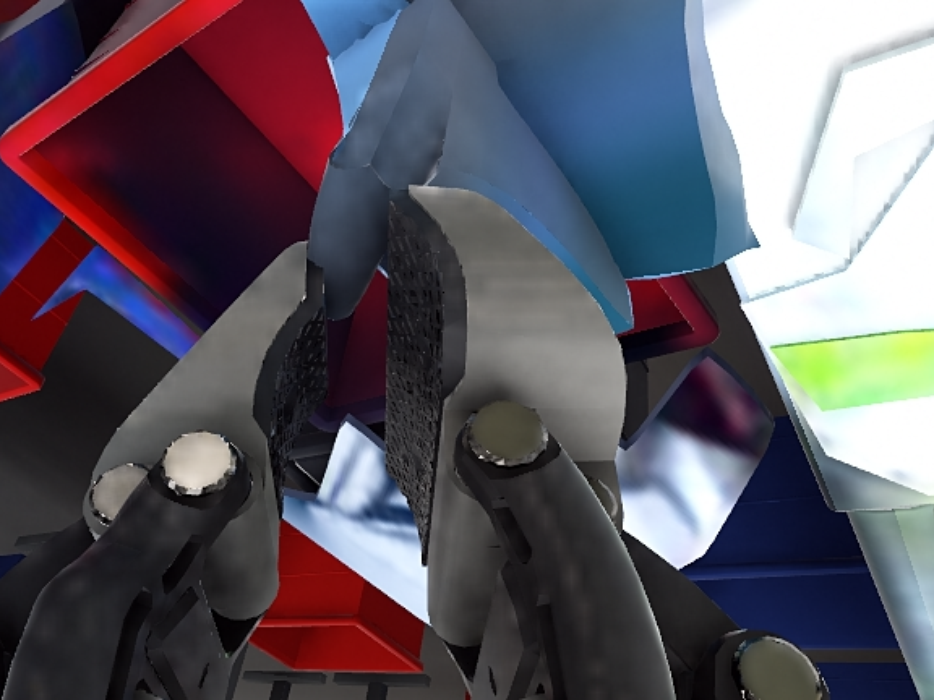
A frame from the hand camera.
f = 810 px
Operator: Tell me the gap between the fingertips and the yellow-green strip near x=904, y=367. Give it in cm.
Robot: 35.6 cm.
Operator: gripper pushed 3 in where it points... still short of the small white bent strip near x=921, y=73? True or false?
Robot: True.
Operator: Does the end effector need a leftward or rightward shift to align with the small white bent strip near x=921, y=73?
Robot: Right.
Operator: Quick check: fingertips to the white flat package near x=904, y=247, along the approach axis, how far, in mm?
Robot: 152 mm.
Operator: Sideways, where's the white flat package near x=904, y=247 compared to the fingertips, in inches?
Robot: Right 8.7 in.
